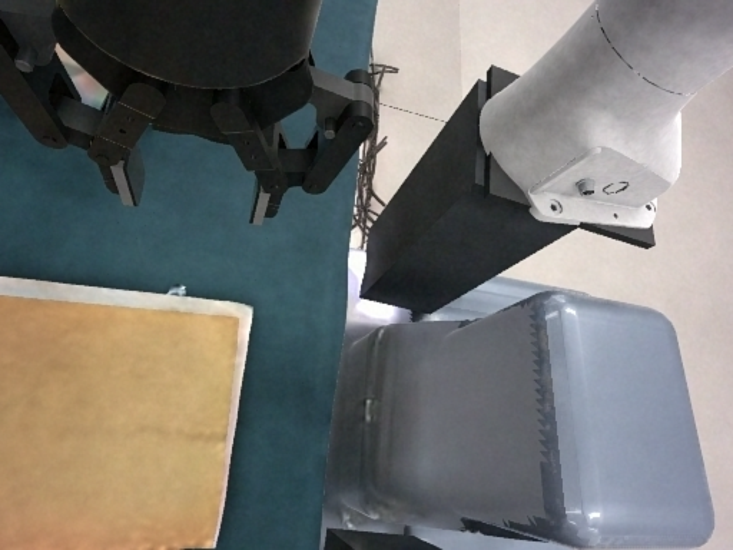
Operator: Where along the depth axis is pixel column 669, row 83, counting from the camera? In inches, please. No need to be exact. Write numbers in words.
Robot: thirteen inches
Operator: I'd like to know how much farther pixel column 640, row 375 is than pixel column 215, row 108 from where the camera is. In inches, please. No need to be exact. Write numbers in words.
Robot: nine inches
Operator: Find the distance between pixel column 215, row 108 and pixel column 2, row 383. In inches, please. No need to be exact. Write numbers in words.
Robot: nine inches
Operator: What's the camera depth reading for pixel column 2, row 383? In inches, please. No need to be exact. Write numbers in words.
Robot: ten inches
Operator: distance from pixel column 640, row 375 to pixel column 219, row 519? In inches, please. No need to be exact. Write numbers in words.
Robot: fourteen inches
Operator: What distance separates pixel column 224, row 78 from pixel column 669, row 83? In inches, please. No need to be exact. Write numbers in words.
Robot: thirteen inches
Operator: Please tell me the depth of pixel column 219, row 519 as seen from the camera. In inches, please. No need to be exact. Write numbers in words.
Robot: ten inches
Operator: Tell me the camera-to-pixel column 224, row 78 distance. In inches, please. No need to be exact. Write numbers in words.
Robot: five inches
